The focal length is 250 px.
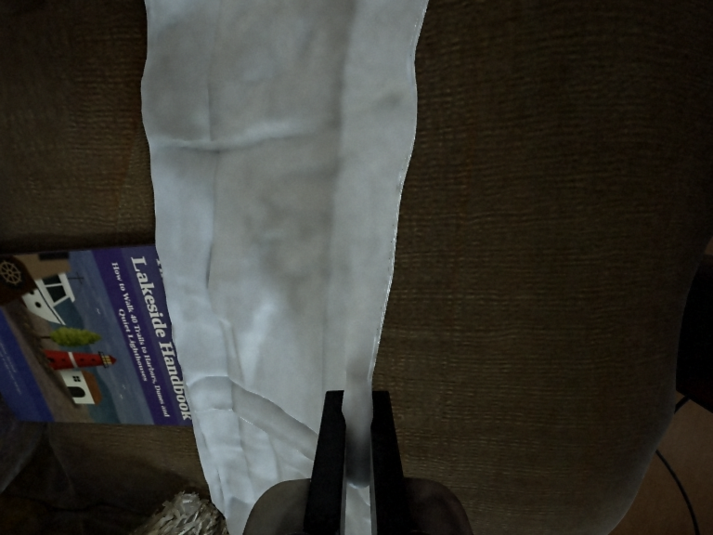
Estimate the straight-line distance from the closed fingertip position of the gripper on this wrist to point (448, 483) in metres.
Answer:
0.195

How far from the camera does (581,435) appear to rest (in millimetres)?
182

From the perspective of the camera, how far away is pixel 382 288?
8.3 cm

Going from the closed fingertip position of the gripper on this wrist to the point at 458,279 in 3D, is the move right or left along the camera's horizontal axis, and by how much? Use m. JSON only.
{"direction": "right", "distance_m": 0.067}

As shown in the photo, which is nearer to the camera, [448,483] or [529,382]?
[529,382]

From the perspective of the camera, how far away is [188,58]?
14.7 cm

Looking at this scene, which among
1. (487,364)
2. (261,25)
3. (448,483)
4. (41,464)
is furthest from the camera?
(41,464)

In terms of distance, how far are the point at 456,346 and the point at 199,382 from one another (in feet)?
0.611

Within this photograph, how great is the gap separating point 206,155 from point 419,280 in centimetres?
15.6

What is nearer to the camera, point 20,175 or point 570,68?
point 570,68

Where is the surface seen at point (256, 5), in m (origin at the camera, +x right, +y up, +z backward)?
(-0.054, 0.141, -0.136)

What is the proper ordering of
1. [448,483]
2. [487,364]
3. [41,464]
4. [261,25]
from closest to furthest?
[261,25] < [487,364] < [448,483] < [41,464]

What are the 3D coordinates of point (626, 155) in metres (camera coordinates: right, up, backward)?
(0.149, 0.062, -0.139)

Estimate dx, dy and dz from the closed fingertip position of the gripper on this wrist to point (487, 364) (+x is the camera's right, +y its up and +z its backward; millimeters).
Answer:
(89, -16, -86)

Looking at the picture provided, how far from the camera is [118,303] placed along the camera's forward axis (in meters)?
0.190

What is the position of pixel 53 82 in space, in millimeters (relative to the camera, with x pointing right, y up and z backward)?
(-200, 122, -167)

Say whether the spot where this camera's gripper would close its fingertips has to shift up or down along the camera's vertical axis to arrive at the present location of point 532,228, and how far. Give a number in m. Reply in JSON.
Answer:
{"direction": "up", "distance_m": 0.073}

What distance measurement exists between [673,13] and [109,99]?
32.9cm

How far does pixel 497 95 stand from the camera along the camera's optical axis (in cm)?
14.1

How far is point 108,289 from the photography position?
0.188 meters

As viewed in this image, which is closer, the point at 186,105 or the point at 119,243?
the point at 186,105

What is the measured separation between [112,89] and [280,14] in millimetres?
130

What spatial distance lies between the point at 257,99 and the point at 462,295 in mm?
164

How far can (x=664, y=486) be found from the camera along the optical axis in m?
0.820

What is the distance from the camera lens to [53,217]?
0.189 meters

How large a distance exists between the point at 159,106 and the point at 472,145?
0.186 metres

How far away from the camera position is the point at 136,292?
0.608 feet
